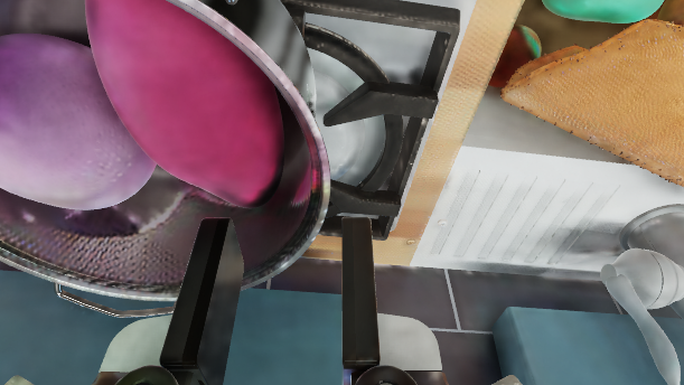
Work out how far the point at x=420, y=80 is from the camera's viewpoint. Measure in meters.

around 0.200 m

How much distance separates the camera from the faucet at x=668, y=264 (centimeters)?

around 25.0 cm

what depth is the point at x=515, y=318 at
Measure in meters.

around 0.269 m

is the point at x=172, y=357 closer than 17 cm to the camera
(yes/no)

yes

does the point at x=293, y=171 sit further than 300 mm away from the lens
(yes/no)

no

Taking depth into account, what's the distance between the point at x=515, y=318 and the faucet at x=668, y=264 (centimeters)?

around 9.0 cm

